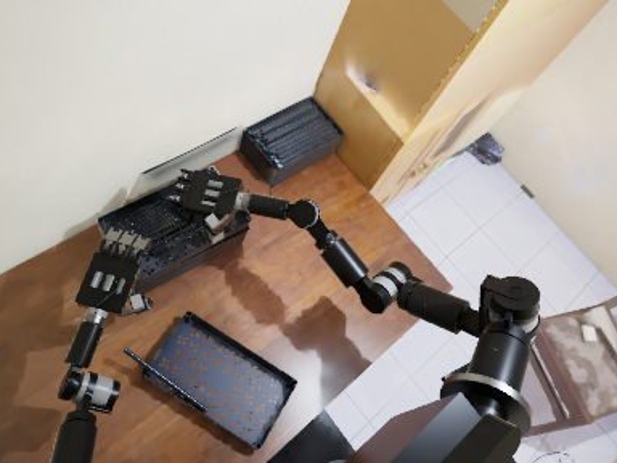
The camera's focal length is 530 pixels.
What is the Euclidean distance between the spot at pixel (436, 95) and the perforated tray at (187, 320)?
89 cm
Tell me if the wooden chair at (609, 365) is beyond 500 cm from the camera.
no
Estimate the distance that separates the wooden chair at (609, 365) and the tall beige panel at (511, 52).
135 cm
